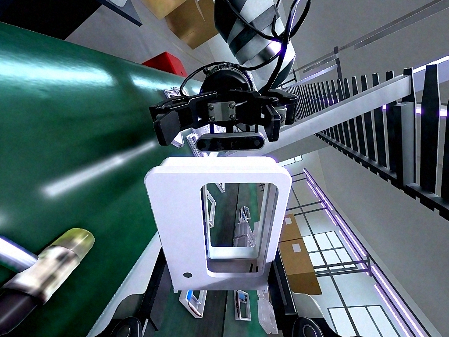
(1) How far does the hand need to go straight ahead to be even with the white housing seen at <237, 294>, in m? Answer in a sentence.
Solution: The white housing seen at <237, 294> lies ahead of the gripper tips, along the gripper axis, by 0.126 m.
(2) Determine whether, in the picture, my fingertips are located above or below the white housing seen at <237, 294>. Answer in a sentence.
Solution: The fingertips appear above the white housing seen at <237, 294> in the picture.
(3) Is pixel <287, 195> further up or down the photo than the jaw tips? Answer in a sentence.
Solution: Pixel <287, 195> is further up in the photo.
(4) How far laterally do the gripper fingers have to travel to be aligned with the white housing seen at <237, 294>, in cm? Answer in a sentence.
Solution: Centering the tool tip on the white housing seen at <237, 294> calls for a sideways translation of 4.0 cm right.
